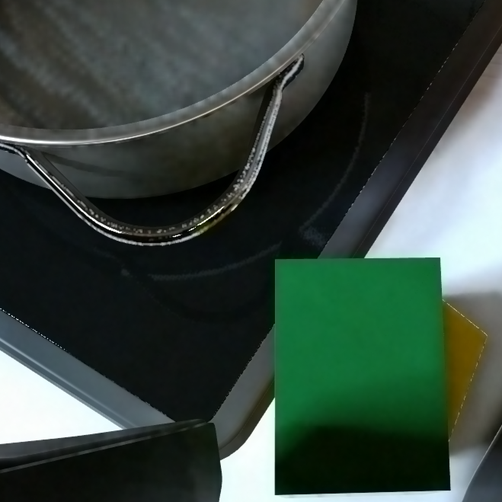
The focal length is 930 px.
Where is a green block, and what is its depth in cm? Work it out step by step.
Pixel: (338, 335)
Endpoints: (359, 258), (362, 495)
Size in the image = sqrt((362 - 359)^2 + (495 - 258)^2) = 237 px
True size: about 3.6 cm
Distance from the camera = focal length * true size / size in the image = 930 * 3.6 / 237 = 14.1 cm
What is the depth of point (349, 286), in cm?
14.5
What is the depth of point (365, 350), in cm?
14.2
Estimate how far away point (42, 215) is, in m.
0.225
